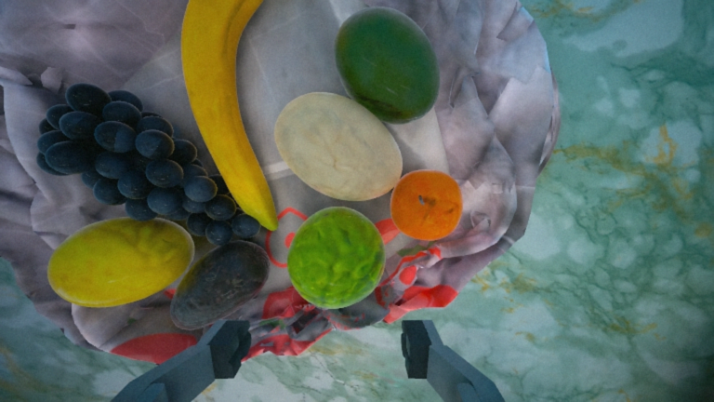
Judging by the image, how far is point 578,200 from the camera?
0.627 ft

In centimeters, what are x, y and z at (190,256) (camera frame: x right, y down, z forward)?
(-13.0, 4.3, 17.2)

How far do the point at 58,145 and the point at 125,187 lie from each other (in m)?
0.035

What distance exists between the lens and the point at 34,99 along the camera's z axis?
0.143 meters

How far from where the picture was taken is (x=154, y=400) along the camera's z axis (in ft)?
0.237

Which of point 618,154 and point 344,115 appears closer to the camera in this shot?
point 344,115

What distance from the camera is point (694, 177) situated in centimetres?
18.7

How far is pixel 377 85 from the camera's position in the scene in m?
0.119

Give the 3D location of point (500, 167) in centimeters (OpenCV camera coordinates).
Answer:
(9.6, -2.2, 14.8)

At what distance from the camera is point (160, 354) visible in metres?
0.175

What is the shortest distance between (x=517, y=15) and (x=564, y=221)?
17.1 centimetres

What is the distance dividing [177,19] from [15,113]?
11.6 centimetres

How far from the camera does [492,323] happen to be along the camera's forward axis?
21.6 centimetres

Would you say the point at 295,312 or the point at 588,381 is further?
the point at 588,381

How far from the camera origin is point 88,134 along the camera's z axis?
0.130 meters

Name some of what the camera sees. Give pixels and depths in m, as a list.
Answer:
- yellow lemon (165, 251): 0.153 m
- bright green fruit (347, 243): 0.133 m
- dark avocado (221, 270): 0.152 m
- deep green fruit (376, 78): 0.118 m
- dark grapes (130, 159): 0.144 m
- yellow banana (241, 166): 0.159 m

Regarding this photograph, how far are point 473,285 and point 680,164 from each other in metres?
0.196
